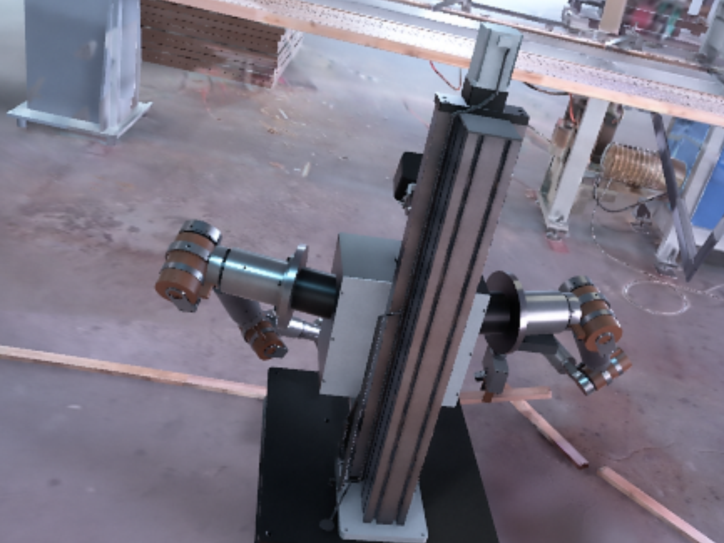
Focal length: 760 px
From the camera's viewpoint, the closer of the spot at pixel (45,236) and the spot at pixel (462,268) is the spot at pixel (462,268).
The real-world distance between the spot at pixel (45,236) and the spot at pixel (462,268) is approximately seven feet.
The spot at pixel (372,400) lies at roughly five feet from the camera.
Of the spot at pixel (346,456) and the spot at pixel (716,323), the lower depth value goes to the spot at pixel (346,456).
